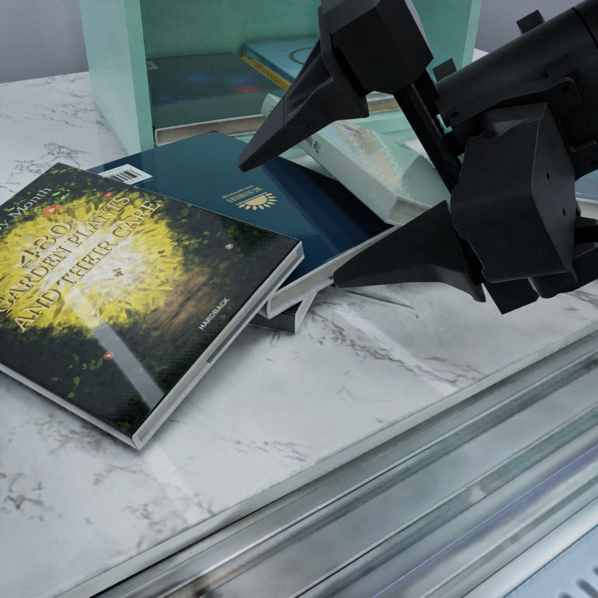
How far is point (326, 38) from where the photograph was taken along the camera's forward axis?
10.52 inches

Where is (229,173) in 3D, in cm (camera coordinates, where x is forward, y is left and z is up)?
(52.6, 5.4, 9.8)

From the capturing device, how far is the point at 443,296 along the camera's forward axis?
0.46m

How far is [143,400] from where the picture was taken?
1.101 ft

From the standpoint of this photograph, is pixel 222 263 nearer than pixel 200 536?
No

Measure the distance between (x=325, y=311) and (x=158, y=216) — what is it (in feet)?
0.41

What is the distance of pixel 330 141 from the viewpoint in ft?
1.59

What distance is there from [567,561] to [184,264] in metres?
0.25

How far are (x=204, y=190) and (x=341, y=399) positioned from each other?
0.675 ft

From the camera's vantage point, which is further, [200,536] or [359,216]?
[359,216]

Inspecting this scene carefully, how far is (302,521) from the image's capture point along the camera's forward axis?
1.029 ft

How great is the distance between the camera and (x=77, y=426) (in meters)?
0.35

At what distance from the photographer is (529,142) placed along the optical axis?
24.8 centimetres

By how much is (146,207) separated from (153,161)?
0.11 meters

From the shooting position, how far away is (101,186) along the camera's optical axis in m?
0.47

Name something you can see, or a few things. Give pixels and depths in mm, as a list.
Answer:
- dark green book [82,305]: 387 mm

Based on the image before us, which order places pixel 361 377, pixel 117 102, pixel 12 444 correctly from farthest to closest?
pixel 117 102, pixel 361 377, pixel 12 444

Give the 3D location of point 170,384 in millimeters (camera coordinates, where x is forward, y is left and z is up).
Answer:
(340, 65, -43)
